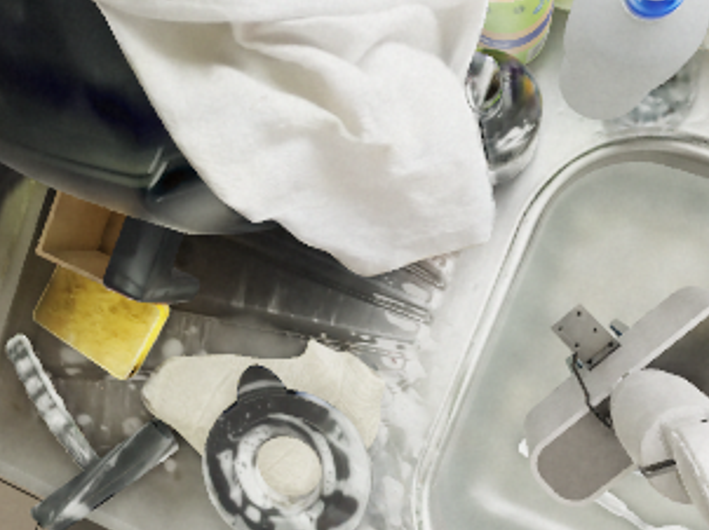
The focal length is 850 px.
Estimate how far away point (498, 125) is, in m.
0.468
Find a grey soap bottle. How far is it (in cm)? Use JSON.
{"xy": [611, 69], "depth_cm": 43.5}
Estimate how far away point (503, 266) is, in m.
0.626
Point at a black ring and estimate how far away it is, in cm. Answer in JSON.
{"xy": [254, 503], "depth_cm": 67.1}
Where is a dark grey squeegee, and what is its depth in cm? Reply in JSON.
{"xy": [111, 477], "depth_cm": 71.0}
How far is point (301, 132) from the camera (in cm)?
37.6
